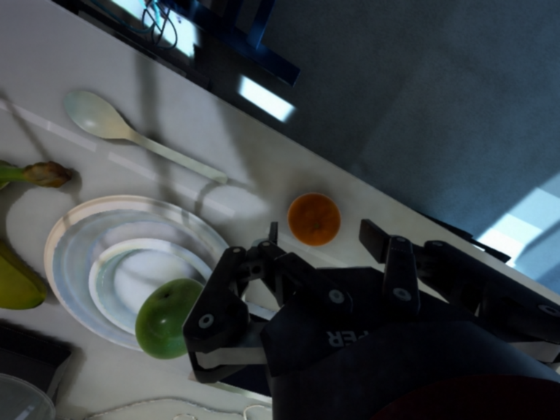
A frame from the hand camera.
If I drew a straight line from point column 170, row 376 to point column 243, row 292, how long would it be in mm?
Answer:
Close to 318 mm.
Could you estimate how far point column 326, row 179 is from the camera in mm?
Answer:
Its depth is about 190 mm.
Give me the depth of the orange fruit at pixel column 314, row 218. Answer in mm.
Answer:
About 158 mm.
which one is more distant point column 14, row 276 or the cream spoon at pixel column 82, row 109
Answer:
It's point column 14, row 276.
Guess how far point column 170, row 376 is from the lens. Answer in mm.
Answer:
Looks like 286 mm.
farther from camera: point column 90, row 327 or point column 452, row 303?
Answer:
Point column 90, row 327, it's more distant.
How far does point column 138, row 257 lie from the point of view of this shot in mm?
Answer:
It's 212 mm away.
